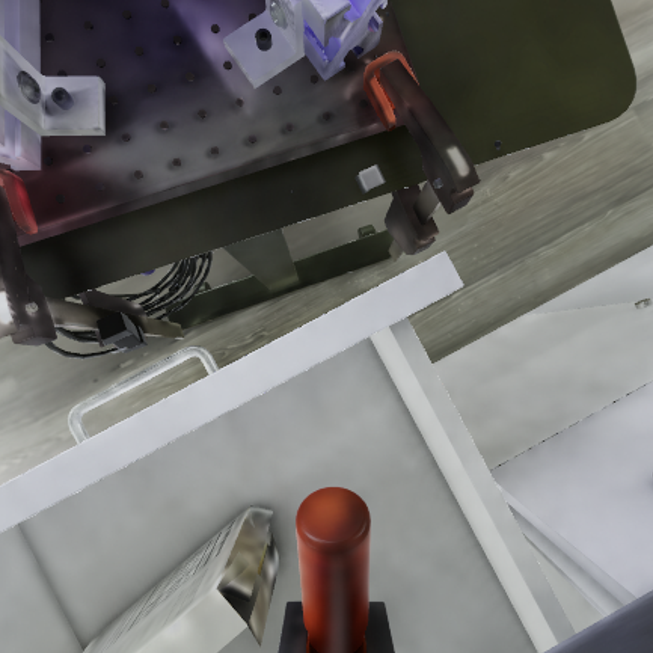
Let me know whether the printed box at pixel (165, 641) is farther from the camera than 0.3 metres. True or false?
Answer: False.
Let me know whether the surface at (617, 174) is farther from the camera than 1.6 metres. True or false?
Answer: False.
Let me know whether the surface at (119, 370) is farther from the camera than 1.4 metres. True or false?
Answer: False.
